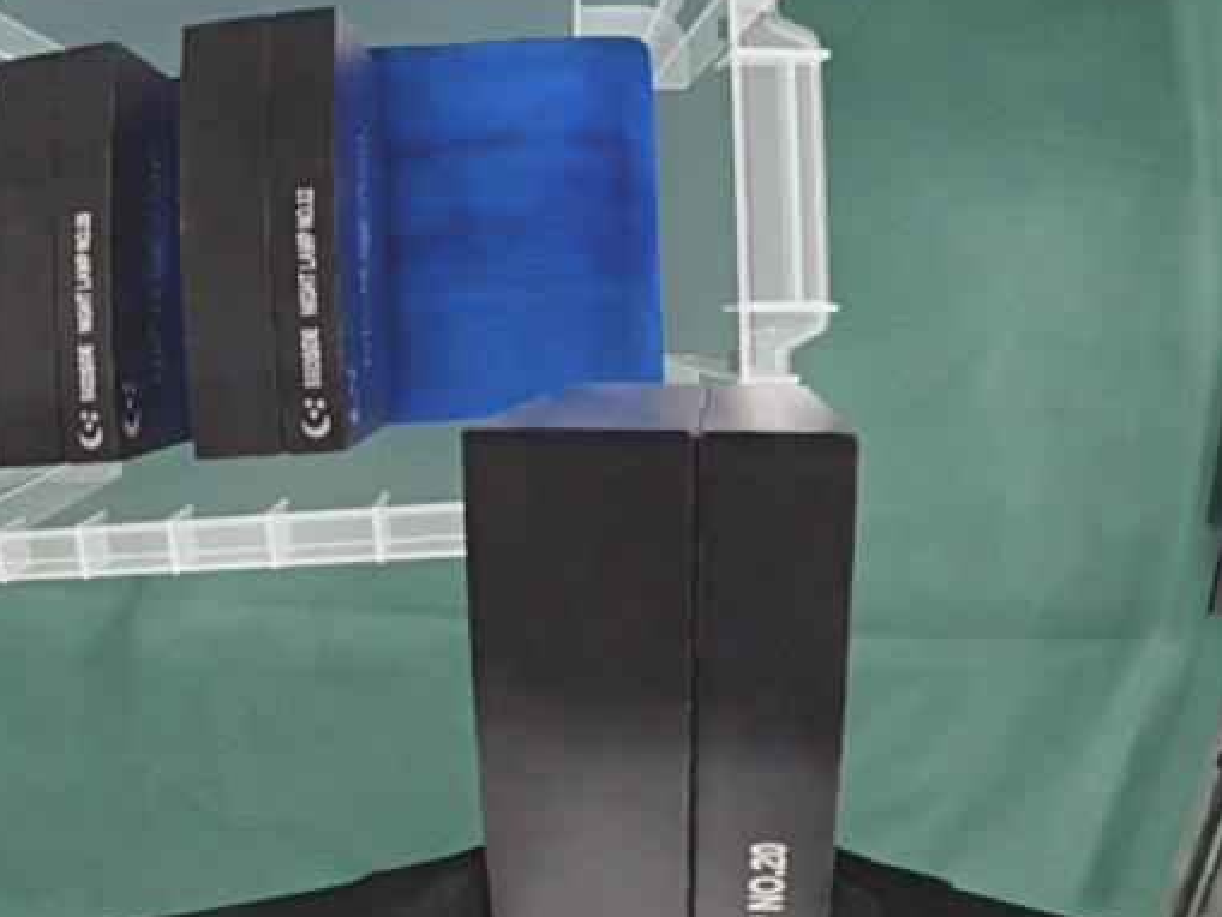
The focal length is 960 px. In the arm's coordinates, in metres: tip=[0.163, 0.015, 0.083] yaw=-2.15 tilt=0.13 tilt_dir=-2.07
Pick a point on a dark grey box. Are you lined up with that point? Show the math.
Dark grey box: pixel (217, 241)
Spot straight below the gripper: (622, 678)
Error right in the picture ≈ -0.118 m
Error up in the picture ≈ 0.109 m
Picture right, in the arm's axes = (cos(yaw), sin(yaw)) = (cos(-2.15), sin(-2.15)) = (-0.547, -0.837)
Picture up, in the arm's axes = (-sin(yaw), cos(yaw)) = (0.837, -0.547)
Move = error right · picture right + error up · picture up = -0.118 · (-0.547, -0.837) + 0.109 · (0.837, -0.547) = (0.156, 0.039) m
New position = tip + move = (0.163, 0.015) + (0.156, 0.039) = (0.319, 0.054) m
Length of the move = √(0.156² + 0.039²) = 0.161 m
Lined up (within 0.02 m)? 0.161 ≥ 0.02, so no
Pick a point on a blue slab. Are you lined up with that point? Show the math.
Blue slab: pixel (505, 284)
Spot straight below the gripper: (622, 678)
Error right in the picture ≈ -0.031 m
Error up in the picture ≈ 0.092 m
Picture right, in the arm's axes = (cos(yaw), sin(yaw)) = (cos(-2.15), sin(-2.15)) = (-0.547, -0.837)
Picture up, in the arm's axes = (-sin(yaw), cos(yaw)) = (0.837, -0.547)
Move = error right · picture right + error up · picture up = -0.031 · (-0.547, -0.837) + 0.092 · (0.837, -0.547) = (0.094, -0.024) m
New position = tip + move = (0.163, 0.015) + (0.094, -0.024) = (0.257, -0.009) m
Length of the move = √(0.094² + (-0.024)²) = 0.097 m
Lined up (within 0.02 m)? 0.097 ≥ 0.02, so no
